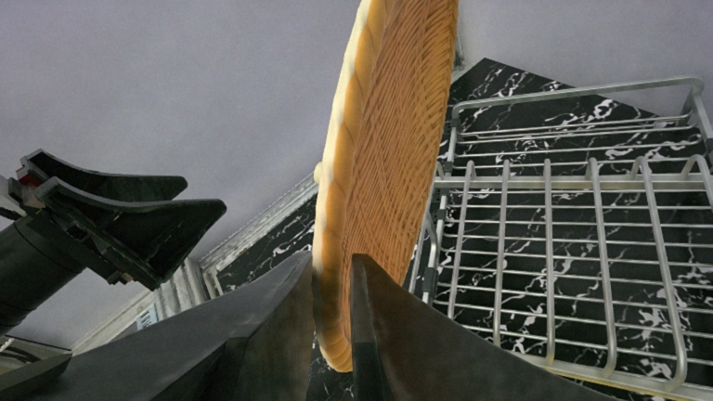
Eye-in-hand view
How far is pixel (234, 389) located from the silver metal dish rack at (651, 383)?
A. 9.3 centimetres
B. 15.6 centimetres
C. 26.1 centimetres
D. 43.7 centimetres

C.

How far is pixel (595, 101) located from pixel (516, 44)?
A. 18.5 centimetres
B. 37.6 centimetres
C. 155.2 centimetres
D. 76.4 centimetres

A.

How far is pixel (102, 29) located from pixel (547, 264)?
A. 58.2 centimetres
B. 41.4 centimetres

A.

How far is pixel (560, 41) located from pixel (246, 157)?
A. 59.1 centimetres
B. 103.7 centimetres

A.

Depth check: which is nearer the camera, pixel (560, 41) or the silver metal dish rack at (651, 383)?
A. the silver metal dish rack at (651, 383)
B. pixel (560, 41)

A.

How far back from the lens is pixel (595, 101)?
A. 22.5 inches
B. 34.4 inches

A.

